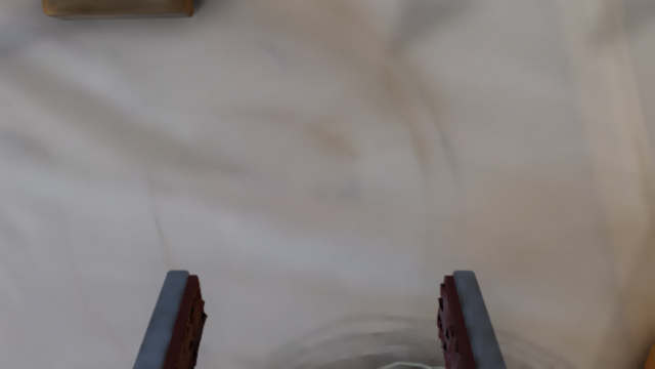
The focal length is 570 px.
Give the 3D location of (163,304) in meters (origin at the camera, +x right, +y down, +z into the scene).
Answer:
(-0.038, 0.028, 0.133)

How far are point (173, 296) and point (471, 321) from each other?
0.070 meters

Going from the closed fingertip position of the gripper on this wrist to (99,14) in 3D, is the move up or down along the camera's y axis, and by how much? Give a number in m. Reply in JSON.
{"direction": "up", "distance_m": 0.087}

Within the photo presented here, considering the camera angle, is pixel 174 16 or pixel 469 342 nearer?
pixel 469 342

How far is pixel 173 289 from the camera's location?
137 mm

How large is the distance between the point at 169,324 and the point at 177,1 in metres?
0.116

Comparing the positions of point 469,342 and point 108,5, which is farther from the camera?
point 108,5

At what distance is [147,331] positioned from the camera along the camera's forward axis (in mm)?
127

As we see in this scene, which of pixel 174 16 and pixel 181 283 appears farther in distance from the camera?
pixel 174 16

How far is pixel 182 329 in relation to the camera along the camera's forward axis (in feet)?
0.422

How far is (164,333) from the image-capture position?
126 millimetres

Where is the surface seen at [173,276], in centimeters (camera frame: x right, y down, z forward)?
(-3.8, 2.3, 14.1)

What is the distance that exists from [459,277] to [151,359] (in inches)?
2.91

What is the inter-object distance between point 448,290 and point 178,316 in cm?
6.4

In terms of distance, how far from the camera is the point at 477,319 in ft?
0.426

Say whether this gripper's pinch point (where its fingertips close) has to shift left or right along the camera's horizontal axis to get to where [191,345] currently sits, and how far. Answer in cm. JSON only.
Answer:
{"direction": "left", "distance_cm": 3.0}

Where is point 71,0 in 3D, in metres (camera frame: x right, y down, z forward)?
(-0.088, -0.063, 0.194)

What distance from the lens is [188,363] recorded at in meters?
0.134

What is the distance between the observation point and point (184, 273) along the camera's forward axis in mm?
142

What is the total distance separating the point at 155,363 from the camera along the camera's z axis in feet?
0.394

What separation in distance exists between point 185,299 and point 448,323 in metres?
0.063

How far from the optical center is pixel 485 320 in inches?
5.10

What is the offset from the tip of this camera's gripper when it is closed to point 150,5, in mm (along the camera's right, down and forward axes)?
(-59, -90, 47)

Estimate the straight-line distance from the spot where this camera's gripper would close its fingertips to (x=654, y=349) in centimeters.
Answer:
15.8
